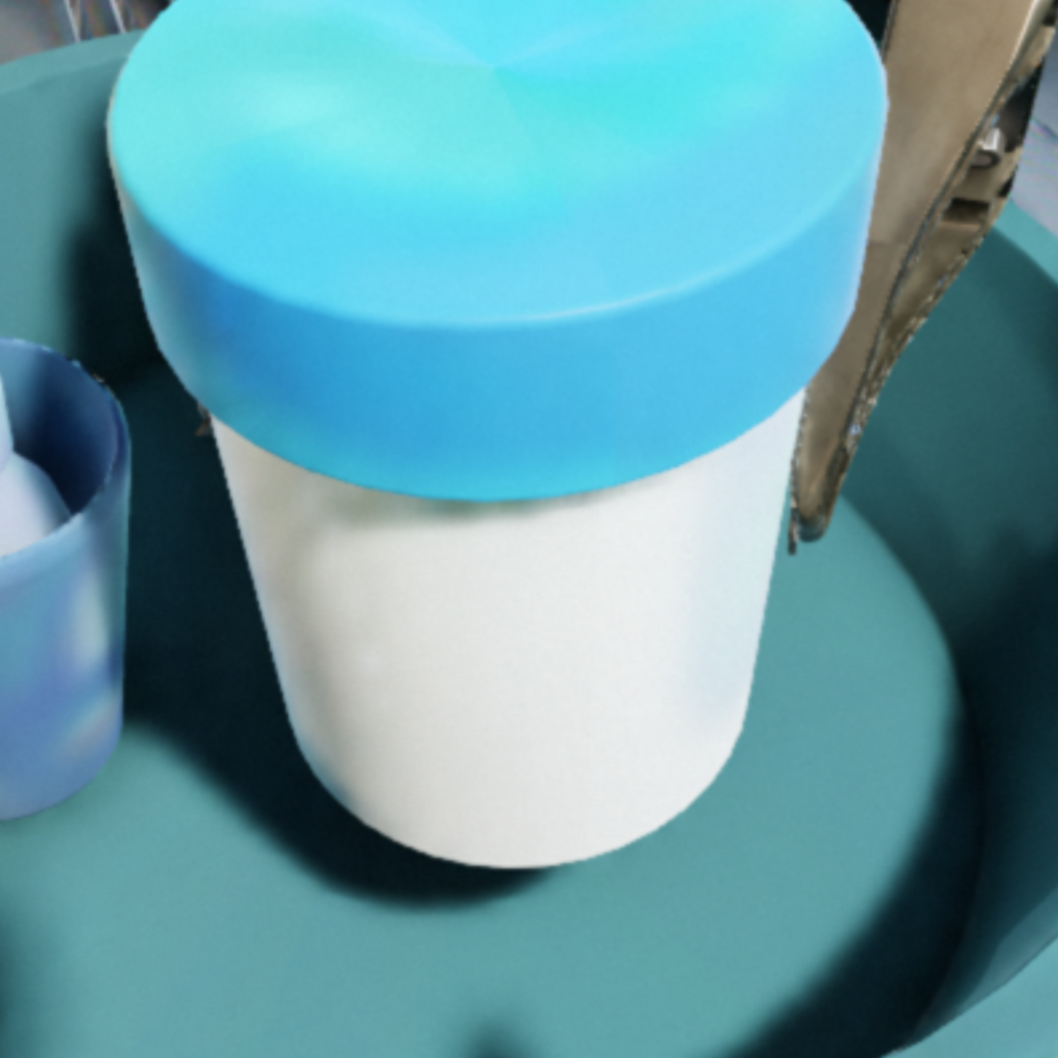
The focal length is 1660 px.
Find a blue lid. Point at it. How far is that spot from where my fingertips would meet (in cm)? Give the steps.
Where the fingertips would meet: at (577, 868), depth ≈ 10.6 cm
Blue lid: at (602, 260), depth ≈ 15.9 cm
Forward = object depth - fingertip depth = 15.9 - 10.6 = 5.3 cm
Right of the fingertips ≈ 0.7 cm
Down from the fingertips ≈ -4.7 cm
Straight-line distance = √(forward² + right² + down²) = √(5.3² + 0.7² + (-4.7)²) = 7.1 cm
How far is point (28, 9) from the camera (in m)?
1.74
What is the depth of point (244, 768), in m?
0.30
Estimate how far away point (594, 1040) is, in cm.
26.3
